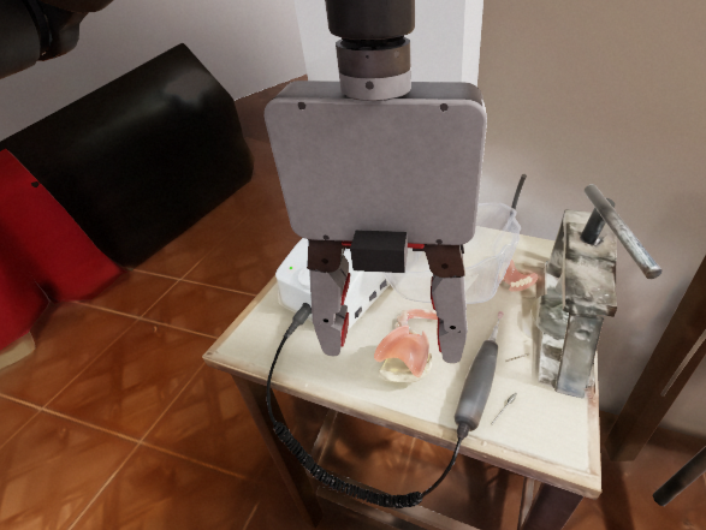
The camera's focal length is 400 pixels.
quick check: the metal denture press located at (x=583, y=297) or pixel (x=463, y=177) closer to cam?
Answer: pixel (x=463, y=177)
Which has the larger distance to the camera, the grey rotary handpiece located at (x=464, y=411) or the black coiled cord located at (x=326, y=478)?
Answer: black coiled cord
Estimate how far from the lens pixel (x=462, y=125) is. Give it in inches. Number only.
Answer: 9.3
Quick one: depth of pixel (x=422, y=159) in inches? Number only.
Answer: 10.2
